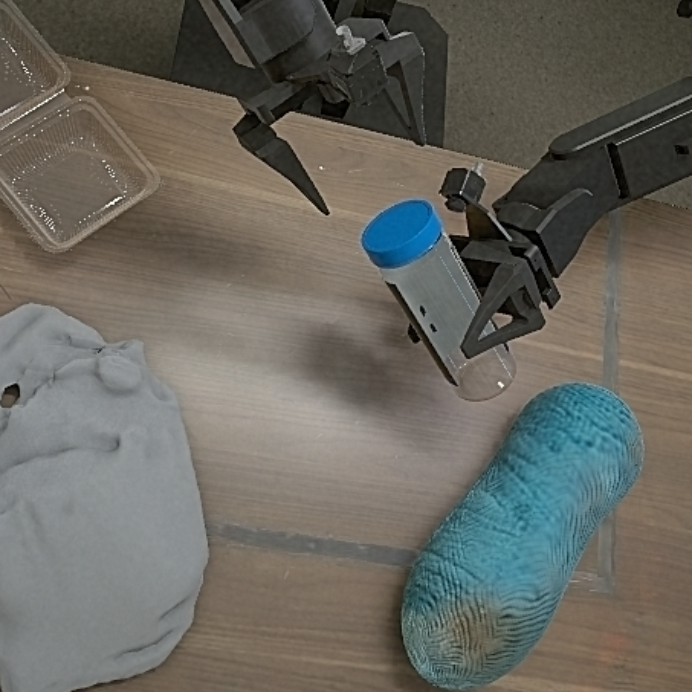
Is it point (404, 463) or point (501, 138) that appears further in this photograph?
point (501, 138)

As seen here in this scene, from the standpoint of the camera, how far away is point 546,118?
6.566 feet

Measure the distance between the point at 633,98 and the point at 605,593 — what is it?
5.604ft

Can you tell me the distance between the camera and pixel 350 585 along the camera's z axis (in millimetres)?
734

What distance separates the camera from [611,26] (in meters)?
2.138

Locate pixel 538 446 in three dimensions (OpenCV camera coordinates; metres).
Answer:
(0.182, 0.093, 0.719)

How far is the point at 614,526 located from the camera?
0.816m

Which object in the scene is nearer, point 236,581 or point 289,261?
point 236,581

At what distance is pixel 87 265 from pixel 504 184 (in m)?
0.490

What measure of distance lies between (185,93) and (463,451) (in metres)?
0.499

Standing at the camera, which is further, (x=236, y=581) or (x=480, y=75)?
(x=480, y=75)

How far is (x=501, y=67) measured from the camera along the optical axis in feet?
6.581

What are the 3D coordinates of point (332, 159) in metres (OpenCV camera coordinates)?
(-0.016, -0.216, 0.834)

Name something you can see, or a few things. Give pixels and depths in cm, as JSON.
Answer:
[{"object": "clear clamshell container", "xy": [42, 135], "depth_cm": 72.5}, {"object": "bottle", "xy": [437, 307], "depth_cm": 59.1}, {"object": "blue yarn", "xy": [495, 620], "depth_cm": 65.4}]

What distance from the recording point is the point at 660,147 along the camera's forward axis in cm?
67.7

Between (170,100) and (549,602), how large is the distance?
0.637 metres

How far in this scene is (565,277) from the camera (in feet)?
2.865

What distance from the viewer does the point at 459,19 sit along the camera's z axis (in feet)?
6.595
